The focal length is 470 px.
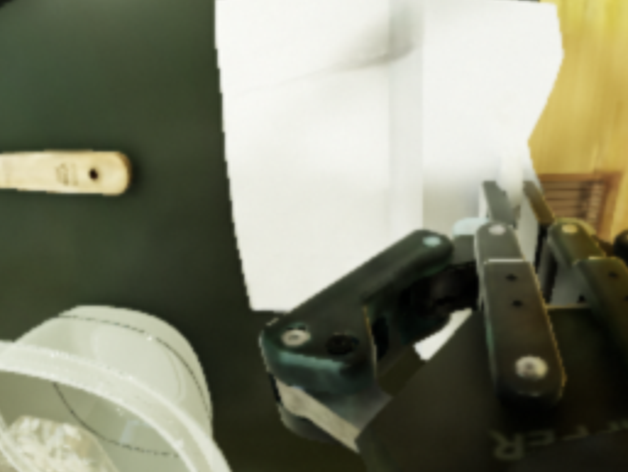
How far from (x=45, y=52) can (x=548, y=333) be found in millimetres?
263

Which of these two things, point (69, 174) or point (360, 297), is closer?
point (360, 297)

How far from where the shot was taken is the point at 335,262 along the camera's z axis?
0.24m

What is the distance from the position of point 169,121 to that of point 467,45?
149mm

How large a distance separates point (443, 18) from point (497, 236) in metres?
0.08

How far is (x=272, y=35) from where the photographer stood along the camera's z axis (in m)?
0.20

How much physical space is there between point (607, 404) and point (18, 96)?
0.30 m

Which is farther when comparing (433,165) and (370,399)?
(433,165)

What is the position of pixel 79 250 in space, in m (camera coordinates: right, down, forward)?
(-0.148, 0.010, 0.268)

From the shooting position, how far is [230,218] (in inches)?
9.61

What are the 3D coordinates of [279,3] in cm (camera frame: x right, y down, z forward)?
(-1.9, -10.1, 18.9)

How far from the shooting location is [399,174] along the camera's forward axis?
0.20m

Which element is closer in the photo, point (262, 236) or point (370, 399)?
point (370, 399)

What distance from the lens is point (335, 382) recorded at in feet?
0.28

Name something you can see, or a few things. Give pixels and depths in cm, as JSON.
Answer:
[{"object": "wooden spoon", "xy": [35, 165], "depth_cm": 23.4}, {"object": "empty clear plastic bowl", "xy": [101, 429], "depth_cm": 31.7}]

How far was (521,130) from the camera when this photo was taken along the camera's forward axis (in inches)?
5.75

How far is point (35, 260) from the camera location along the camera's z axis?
0.28 meters

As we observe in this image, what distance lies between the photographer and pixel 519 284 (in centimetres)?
8.9
